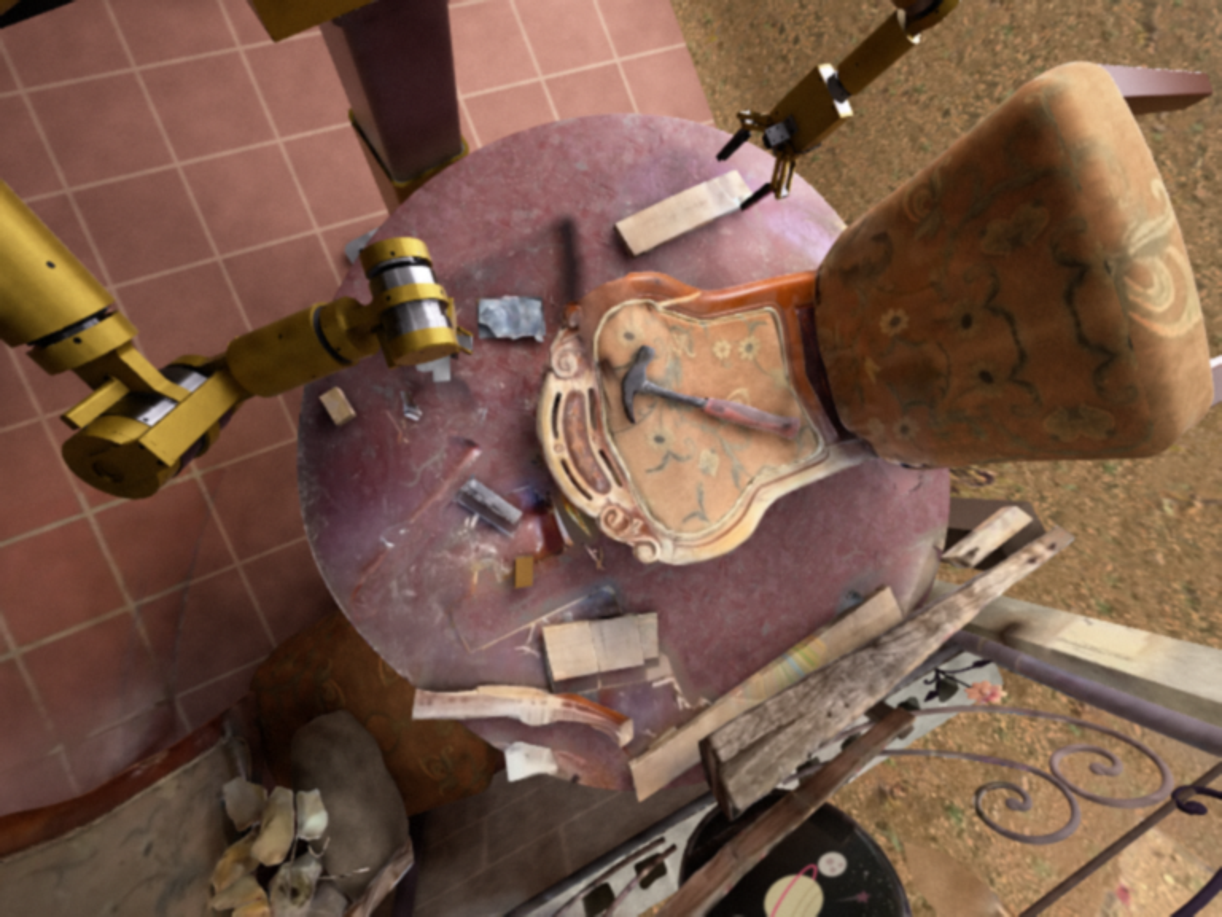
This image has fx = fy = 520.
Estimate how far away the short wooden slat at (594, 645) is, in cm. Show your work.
Actual span ≈ 20.3 cm
Edges: (547, 652), (656, 636)
Span in pixels = √((656 − 547)² + (652 − 636)²) = 110 px
Depth = focal length × actual span ÷ span in pixels = 520 × 20.3 ÷ 110 = 96.0 cm
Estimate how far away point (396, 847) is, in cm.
119.2
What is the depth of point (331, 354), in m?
0.506
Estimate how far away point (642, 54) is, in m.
1.836
